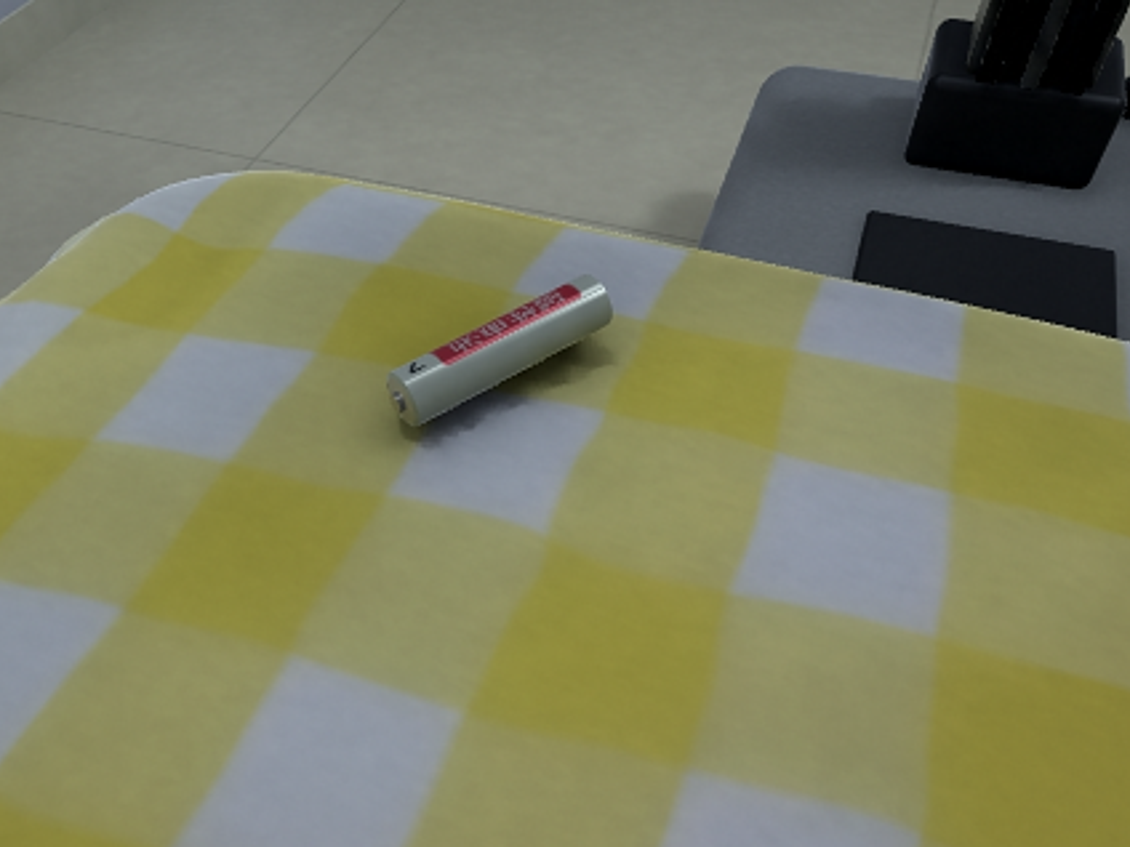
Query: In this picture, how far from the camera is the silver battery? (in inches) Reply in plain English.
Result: The depth at the silver battery is 7.0 in.
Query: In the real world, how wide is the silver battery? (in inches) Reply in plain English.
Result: Edge to edge, the silver battery spans 0.4 in.
